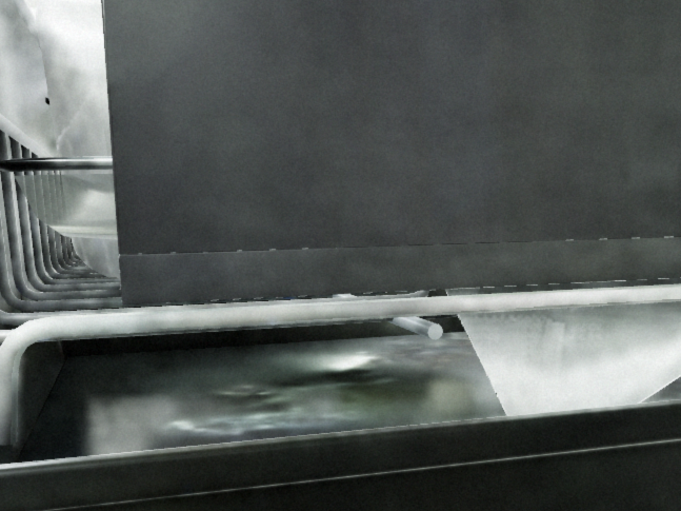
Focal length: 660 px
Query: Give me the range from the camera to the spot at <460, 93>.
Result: approx. 12.6 cm
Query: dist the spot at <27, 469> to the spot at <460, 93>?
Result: approx. 9.7 cm
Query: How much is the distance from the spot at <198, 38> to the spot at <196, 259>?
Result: approx. 3.6 cm
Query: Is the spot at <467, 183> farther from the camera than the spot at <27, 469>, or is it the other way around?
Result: the spot at <467, 183>
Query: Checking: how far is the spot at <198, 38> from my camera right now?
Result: approx. 11.2 cm
